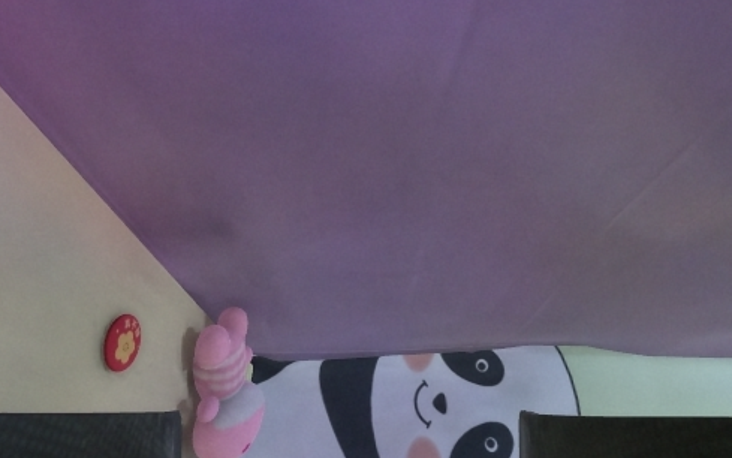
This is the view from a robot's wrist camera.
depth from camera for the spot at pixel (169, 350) 43.1 centimeters
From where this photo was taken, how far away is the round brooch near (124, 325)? 33.6 centimeters
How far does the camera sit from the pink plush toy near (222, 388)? 48.2 centimeters
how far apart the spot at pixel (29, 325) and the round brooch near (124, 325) 9.3 centimeters
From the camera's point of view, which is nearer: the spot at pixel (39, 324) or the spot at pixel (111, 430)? the spot at pixel (111, 430)
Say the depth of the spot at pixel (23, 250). 24.2 centimeters
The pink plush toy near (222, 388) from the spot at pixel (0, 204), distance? 33.8 centimeters
